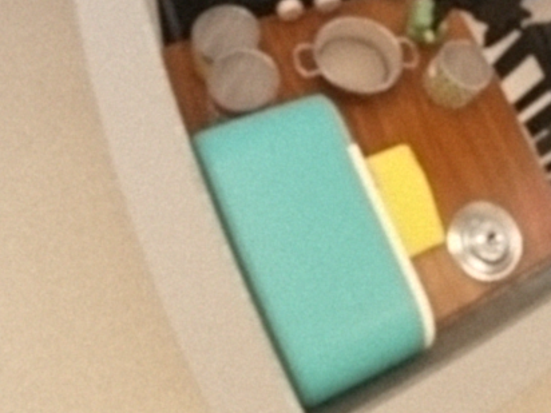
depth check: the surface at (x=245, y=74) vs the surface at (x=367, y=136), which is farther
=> The surface at (x=367, y=136).
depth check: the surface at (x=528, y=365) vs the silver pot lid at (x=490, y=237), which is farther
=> The silver pot lid at (x=490, y=237).
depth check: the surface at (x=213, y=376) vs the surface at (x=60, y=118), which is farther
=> The surface at (x=60, y=118).
